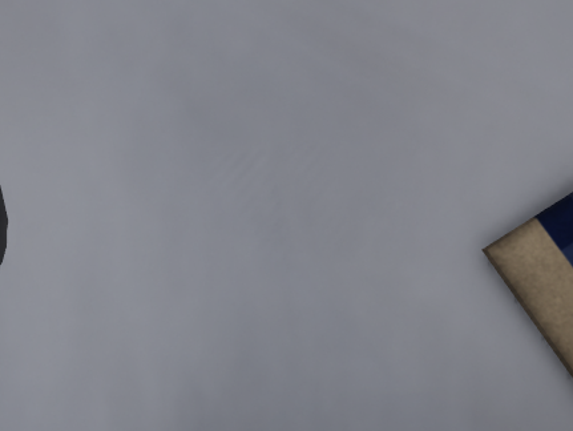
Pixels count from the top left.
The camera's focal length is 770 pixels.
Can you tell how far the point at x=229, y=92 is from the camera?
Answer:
12.6 in from the camera.
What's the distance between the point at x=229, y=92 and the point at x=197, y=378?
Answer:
Just about 4.6 in.
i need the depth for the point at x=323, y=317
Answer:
Approximately 11.8 in.
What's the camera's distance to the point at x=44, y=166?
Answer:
Approximately 11.9 in.
